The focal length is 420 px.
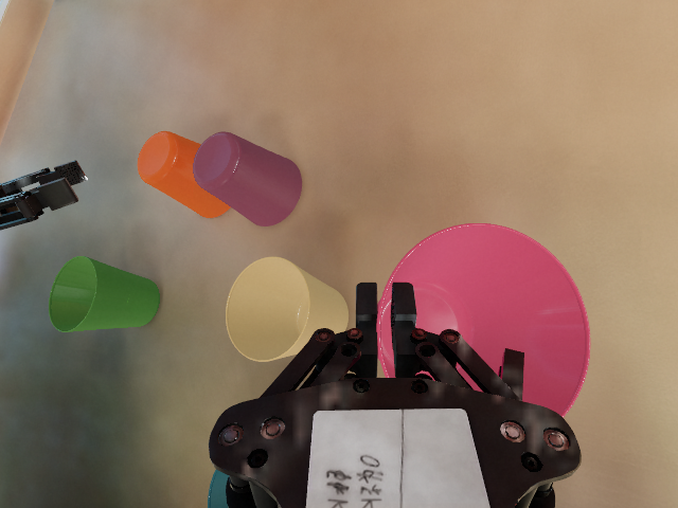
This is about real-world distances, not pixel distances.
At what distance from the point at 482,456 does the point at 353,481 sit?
0.102 feet

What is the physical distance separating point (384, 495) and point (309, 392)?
33 mm

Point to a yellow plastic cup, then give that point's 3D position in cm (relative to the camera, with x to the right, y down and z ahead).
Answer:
(286,320), at (-4.8, 6.1, 38.9)

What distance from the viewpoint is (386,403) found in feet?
0.362

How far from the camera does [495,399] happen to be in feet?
0.360

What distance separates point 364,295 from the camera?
152 mm

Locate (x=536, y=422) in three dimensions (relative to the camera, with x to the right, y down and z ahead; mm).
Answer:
(50, 43, 104)

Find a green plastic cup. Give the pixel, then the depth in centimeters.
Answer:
(114, 294), 44.5 centimeters

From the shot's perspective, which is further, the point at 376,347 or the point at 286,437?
the point at 376,347

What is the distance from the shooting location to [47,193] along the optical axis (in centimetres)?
31.3

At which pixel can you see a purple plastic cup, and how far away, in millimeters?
[274, 183], 408 millimeters

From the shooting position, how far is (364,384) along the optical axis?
0.381 feet

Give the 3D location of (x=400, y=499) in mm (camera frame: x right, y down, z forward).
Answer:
(14, 53, 90)

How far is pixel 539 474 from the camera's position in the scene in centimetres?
9.3

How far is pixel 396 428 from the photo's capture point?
10.4 cm

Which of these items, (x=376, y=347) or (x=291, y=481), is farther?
(x=376, y=347)

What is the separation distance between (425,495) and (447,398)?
0.027 meters

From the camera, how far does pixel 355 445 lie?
101 millimetres
